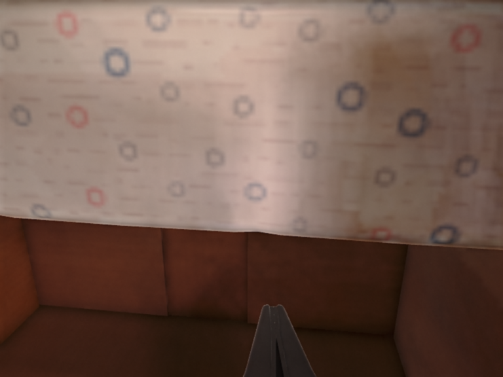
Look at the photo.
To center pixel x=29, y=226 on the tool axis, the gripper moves 8.0 inches to the left and 2.2 inches down.
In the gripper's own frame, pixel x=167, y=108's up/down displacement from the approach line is 2.3 inches up.
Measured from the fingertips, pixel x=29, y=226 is 12.0 inches away.
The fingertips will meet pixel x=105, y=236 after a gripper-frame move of 5.2 inches to the left, 2.4 inches down and 8.4 inches forward.
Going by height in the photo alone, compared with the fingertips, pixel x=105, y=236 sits higher.
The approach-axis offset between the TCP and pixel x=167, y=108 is 1.4 inches.
